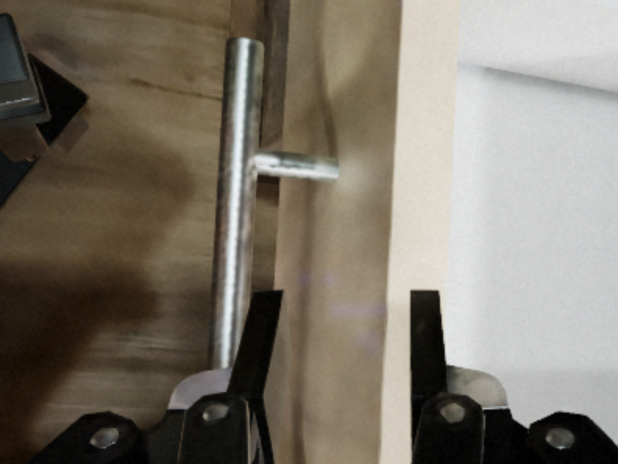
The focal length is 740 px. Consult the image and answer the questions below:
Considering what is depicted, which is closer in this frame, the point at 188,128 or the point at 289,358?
the point at 289,358

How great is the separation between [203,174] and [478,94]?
2.404 feet

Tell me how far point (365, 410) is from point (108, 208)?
82.5cm

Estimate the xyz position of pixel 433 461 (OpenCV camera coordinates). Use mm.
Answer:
(21, 38, 120)

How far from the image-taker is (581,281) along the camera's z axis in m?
0.321

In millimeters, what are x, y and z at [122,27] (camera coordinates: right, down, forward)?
(-236, -262, 997)

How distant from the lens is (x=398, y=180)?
0.648ft

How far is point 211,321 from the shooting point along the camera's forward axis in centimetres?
23.0

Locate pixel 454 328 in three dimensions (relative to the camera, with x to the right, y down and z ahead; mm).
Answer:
(61, 40, 302)

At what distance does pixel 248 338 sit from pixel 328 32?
0.145m

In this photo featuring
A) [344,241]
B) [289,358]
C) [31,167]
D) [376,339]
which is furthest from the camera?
[31,167]

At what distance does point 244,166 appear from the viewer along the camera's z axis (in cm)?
23.1

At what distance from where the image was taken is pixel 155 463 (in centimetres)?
13.3

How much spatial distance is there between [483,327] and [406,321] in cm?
12.1

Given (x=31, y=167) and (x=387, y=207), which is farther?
(x=31, y=167)

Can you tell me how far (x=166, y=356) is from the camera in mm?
986

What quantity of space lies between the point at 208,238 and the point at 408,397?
0.831 meters

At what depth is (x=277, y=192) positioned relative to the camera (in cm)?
103.8

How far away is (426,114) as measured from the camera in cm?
20.1

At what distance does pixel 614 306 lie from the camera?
1.067 ft

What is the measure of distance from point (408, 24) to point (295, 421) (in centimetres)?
14.6

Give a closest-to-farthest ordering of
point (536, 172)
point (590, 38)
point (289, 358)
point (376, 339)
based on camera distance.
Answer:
1. point (289, 358)
2. point (376, 339)
3. point (590, 38)
4. point (536, 172)

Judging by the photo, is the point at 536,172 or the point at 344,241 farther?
the point at 536,172
